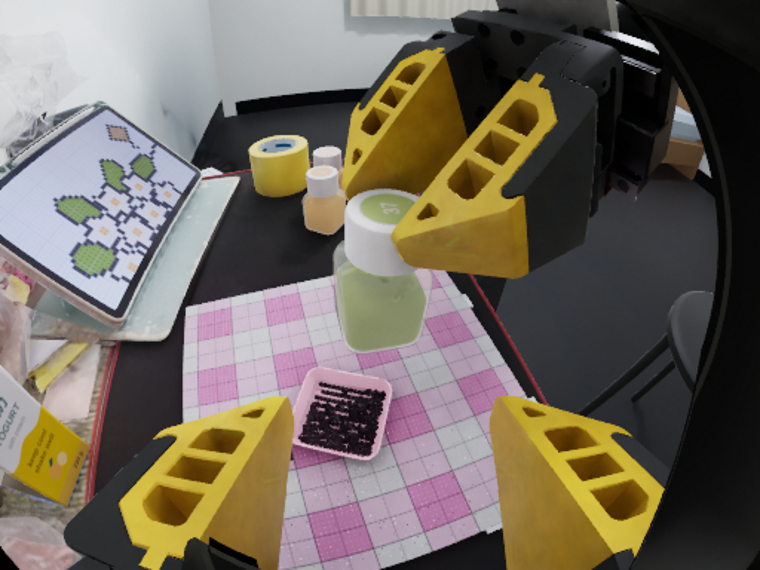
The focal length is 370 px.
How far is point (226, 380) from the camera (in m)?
0.220
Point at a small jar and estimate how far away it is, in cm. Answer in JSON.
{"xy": [361, 297], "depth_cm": 12.1}
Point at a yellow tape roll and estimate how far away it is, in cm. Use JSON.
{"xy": [290, 166], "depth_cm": 37.2}
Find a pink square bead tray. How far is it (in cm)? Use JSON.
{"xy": [316, 379], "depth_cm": 22.0}
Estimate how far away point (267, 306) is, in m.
0.269
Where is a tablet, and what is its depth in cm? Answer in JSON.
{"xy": [109, 189], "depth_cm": 28.1}
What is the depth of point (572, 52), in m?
0.081
